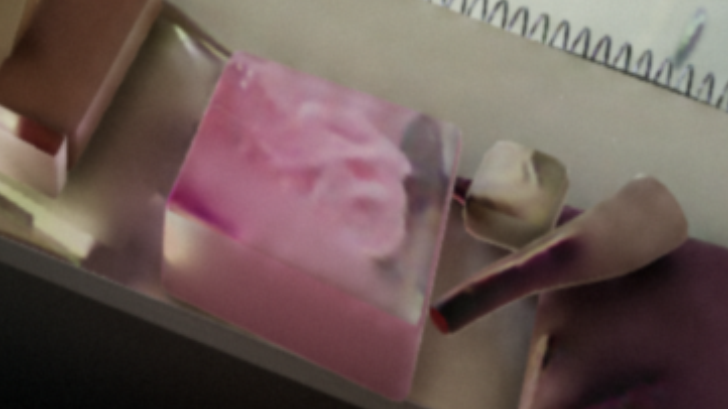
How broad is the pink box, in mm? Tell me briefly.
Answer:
72 millimeters
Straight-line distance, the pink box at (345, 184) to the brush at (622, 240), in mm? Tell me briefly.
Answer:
74 millimeters or so.
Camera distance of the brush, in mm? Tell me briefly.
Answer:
Around 782 millimeters.
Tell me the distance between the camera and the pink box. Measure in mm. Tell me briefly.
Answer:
795 millimeters from the camera.
